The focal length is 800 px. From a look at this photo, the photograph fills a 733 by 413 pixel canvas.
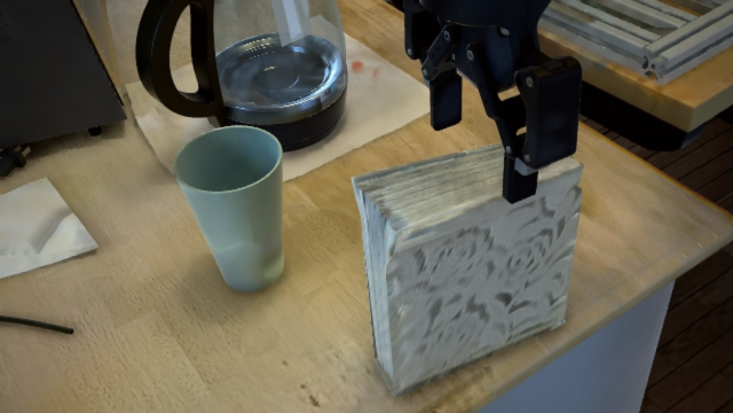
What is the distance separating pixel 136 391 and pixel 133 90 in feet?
1.421

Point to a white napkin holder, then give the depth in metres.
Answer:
(446, 332), 0.579 metres

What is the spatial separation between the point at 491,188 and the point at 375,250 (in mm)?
87

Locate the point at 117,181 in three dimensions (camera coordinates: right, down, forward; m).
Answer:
(-0.257, -0.025, 0.824)

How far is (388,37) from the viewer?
100.8 centimetres

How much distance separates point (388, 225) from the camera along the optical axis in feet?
1.619

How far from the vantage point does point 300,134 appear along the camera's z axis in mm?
820

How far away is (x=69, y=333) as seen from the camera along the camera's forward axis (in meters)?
0.669

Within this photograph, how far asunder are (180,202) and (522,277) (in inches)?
14.60

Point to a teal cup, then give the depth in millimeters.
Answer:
[215,189], 686 millimeters

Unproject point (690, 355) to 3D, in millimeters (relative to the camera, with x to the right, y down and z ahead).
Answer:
(674, 309, 1661)

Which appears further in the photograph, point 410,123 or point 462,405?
point 410,123

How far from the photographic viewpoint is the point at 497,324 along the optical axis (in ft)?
1.973

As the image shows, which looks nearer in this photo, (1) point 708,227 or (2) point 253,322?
(2) point 253,322

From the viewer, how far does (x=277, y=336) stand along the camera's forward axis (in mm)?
656

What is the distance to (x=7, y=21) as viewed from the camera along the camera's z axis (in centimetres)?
76.4

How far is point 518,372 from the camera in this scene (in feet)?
2.035

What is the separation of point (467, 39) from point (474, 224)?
126 millimetres

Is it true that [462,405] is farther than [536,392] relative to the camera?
No
